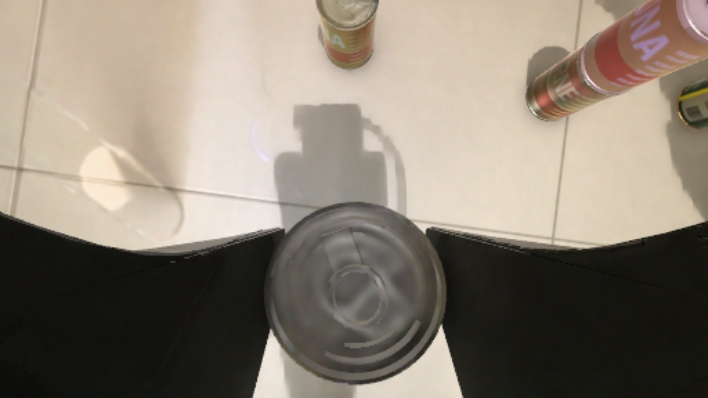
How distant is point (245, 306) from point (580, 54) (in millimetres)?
315

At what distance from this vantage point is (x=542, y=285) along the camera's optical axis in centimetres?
4.9

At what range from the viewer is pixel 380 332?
0.094m

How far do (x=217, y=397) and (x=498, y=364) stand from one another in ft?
0.191

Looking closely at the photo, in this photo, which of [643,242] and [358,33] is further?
[358,33]

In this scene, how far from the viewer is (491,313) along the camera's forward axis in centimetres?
6.6

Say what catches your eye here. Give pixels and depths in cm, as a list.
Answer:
- can [567,80]: 27.1 cm

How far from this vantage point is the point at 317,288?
94 millimetres

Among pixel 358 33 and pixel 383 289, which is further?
pixel 358 33

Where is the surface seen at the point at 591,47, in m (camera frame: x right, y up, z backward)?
(0.188, 0.120, -0.244)

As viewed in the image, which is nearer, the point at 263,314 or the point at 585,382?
the point at 585,382

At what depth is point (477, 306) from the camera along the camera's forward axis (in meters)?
0.072

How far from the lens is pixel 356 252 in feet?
0.305

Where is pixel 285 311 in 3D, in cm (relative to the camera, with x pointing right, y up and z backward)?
(-2.1, -3.4, -9.3)

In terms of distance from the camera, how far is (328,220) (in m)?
0.094

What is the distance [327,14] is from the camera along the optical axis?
0.260 metres

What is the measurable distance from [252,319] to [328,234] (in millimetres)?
31
